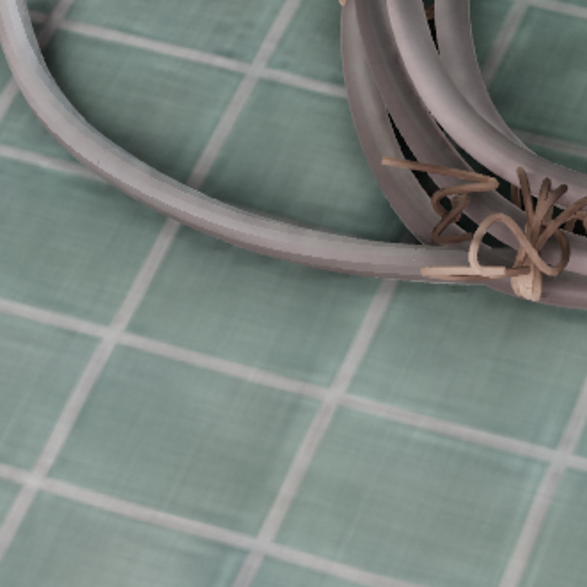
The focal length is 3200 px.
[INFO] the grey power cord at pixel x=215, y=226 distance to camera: 66.0 cm.
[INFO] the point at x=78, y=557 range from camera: 61.3 cm.
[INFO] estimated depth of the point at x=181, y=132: 68.5 cm.
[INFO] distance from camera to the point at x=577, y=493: 61.7 cm.
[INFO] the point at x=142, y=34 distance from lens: 70.5 cm.
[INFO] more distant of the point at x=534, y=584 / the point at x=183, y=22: The point at x=183, y=22.
